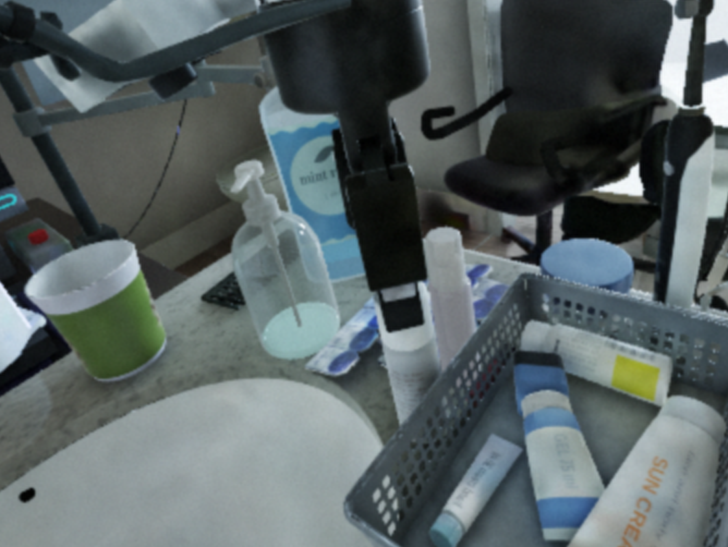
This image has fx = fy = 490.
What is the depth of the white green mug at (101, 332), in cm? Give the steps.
True size ~ 13.0 cm
Edges: (72, 251), (119, 380)
Size in the image = sqrt((119 - 72)**2 + (380 - 251)**2) = 137 px
Distance = focal length * true size / size in the image = 490 * 13.0 / 137 = 46.5 cm
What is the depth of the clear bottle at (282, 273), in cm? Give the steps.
True size ~ 17.5 cm
Edges: (245, 162), (309, 354)
Size in the image = sqrt((309 - 245)**2 + (354 - 162)**2) = 202 px
Distance = focal length * true size / size in the image = 490 * 17.5 / 202 = 42.5 cm
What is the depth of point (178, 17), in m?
0.17
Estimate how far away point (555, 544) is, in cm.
26.8
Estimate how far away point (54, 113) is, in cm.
87.5
